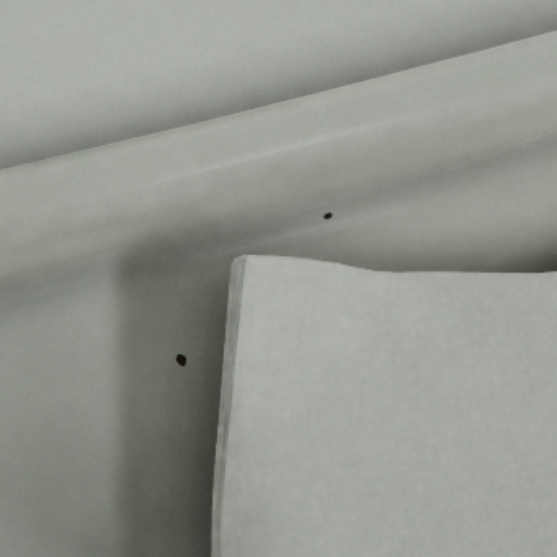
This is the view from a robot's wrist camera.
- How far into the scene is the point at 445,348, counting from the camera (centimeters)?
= 16.5
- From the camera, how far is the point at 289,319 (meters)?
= 0.153
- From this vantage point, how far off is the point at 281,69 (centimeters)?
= 19.9
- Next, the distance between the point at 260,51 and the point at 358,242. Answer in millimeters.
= 41
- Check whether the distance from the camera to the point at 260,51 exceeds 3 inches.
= yes
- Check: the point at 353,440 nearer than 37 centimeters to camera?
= yes
